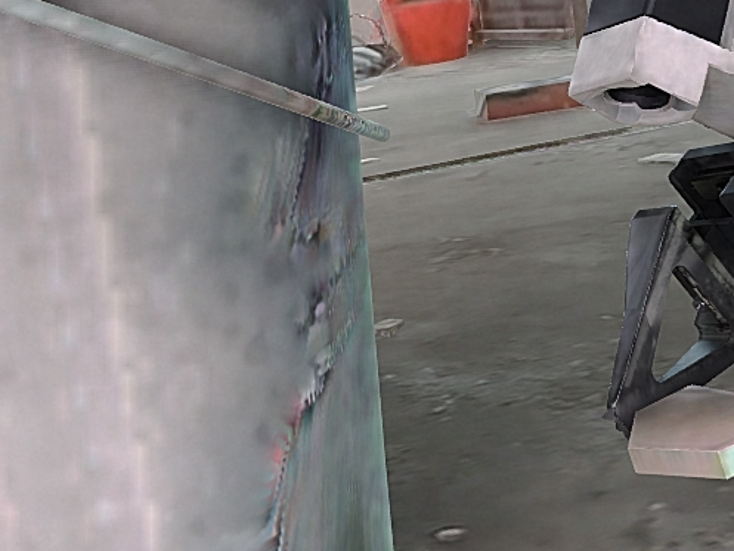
Straight-line distance, point (380, 226) to the five-sided shard located at (702, 426): 87.2 cm.
The depth of the five-sided shard located at (702, 426) is 34.8 cm.
From the viewpoint of this photo, the brick located at (539, 95) is 178.1 cm away.
Point (452, 522) sits 57.3 cm from the camera.
Point (665, 56) sits 33.2 cm from the camera.
Relative to the camera, point (561, 358) sits at a depth of 76.9 cm.
The 3D distance between point (189, 378) and the brick located at (539, 95) comes to 153.3 cm.
The camera depth at point (189, 378) is 31.4 cm.
